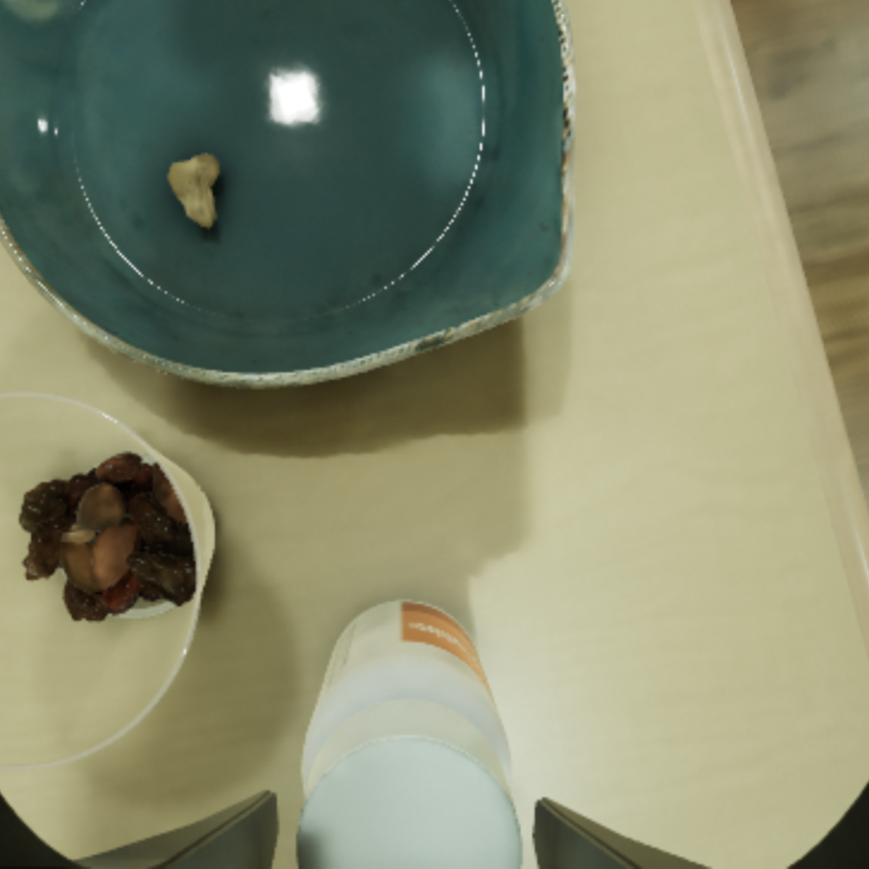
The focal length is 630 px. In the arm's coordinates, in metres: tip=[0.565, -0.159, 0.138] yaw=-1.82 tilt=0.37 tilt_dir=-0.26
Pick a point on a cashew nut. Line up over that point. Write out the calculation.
Cashew nut: pixel (194, 196)
Spot straight below the gripper: (403, 684)
Offset right in the image ≈ -0.066 m
Offset up in the image ≈ 0.157 m
Image right, in the arm's axes = (cos(yaw), sin(yaw)) = (cos(-1.82), sin(-1.82)) = (-0.247, -0.969)
Image up, in the arm's axes = (-sin(yaw), cos(yaw)) = (0.969, -0.247)
Move = offset right * image right + offset up * image up = -0.066 * (-0.247, -0.969) + 0.157 * (0.969, -0.247) = (0.168, 0.025) m
New position = tip + move = (0.565, -0.159) + (0.168, 0.025) = (0.733, -0.134) m
Distance to move = sqrt(0.168^2 + 0.025^2) = 0.170 m
Lined up before moving (within 0.02 m)? 0.170 >= 0.02, so no
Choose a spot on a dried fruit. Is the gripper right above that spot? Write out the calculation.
Dried fruit: pixel (165, 574)
Spot straight below the gripper: (403, 684)
Offset right in the image ≈ -0.074 m
Offset up in the image ≈ 0.039 m
Image right, in the arm's axes = (cos(yaw), sin(yaw)) = (cos(-1.82), sin(-1.82)) = (-0.247, -0.969)
Image up, in the arm's axes = (-sin(yaw), cos(yaw)) = (0.969, -0.247)
Move = offset right * image right + offset up * image up = -0.074 * (-0.247, -0.969) + 0.039 * (0.969, -0.247) = (0.056, 0.062) m
New position = tip + move = (0.565, -0.159) + (0.056, 0.062) = (0.621, -0.097) m
Distance to move = sqrt(0.056^2 + 0.062^2) = 0.084 m
Lined up (within 0.02 m)? 0.084 >= 0.02, so no
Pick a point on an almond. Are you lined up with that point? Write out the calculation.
Almond: pixel (108, 552)
Spot straight below the gripper: (403, 684)
Offset right in the image ≈ -0.092 m
Offset up in the image ≈ 0.046 m
Image right, in the arm's axes = (cos(yaw), sin(yaw)) = (cos(-1.82), sin(-1.82)) = (-0.247, -0.969)
Image up, in the arm's axes = (-sin(yaw), cos(yaw)) = (0.969, -0.247)
Move = offset right * image right + offset up * image up = -0.092 * (-0.247, -0.969) + 0.046 * (0.969, -0.247) = (0.067, 0.078) m
New position = tip + move = (0.565, -0.159) + (0.067, 0.078) = (0.632, -0.081) m
Distance to move = sqrt(0.067^2 + 0.078^2) = 0.103 m
Lined up (within 0.02 m)? 0.103 >= 0.02, so no
